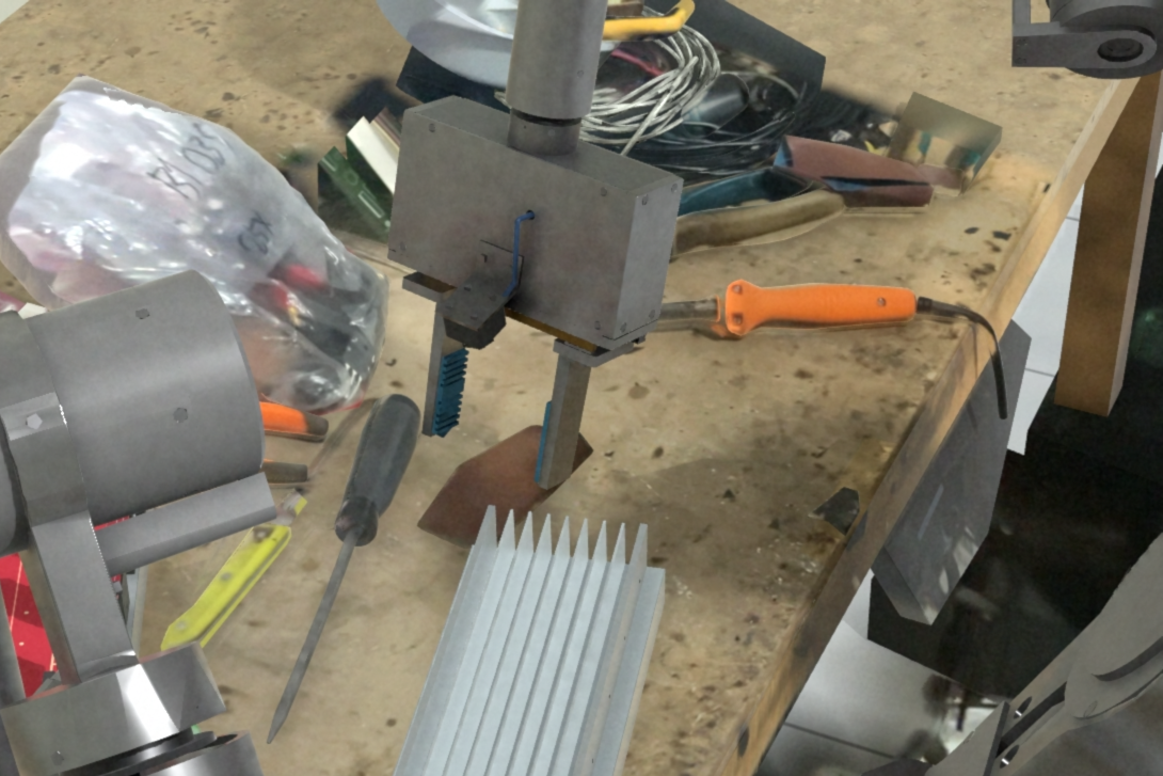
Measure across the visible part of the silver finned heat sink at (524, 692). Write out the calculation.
Actual size ≈ 10.2 cm
Opposite edges: (428, 669), (634, 720)
Apparent size = √((634 − 428)² + (720 − 669)²) = 212 px
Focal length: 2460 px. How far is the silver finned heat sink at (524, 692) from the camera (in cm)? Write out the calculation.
Depth = focal length × actual size / apparent size = 2460 × 10.2 / 212 = 118.4 cm
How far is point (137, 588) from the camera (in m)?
1.24
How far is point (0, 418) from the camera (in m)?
0.57
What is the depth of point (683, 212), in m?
1.51
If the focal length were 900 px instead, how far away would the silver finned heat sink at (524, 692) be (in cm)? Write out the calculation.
Depth = focal length × actual size / apparent size = 900 × 10.2 / 212 = 43.3 cm
